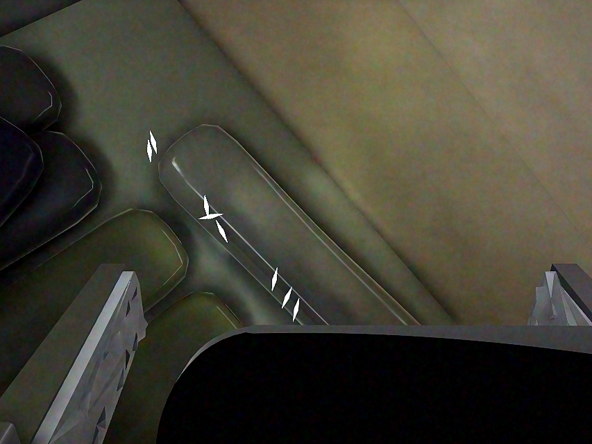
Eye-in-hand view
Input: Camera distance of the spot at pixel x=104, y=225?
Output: About 27cm.
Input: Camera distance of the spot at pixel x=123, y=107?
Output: About 32cm.
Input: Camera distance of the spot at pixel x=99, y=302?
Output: About 8cm.
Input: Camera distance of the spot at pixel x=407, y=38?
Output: About 25cm.
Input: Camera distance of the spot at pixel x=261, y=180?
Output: About 31cm.
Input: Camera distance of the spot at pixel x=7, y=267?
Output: About 27cm.
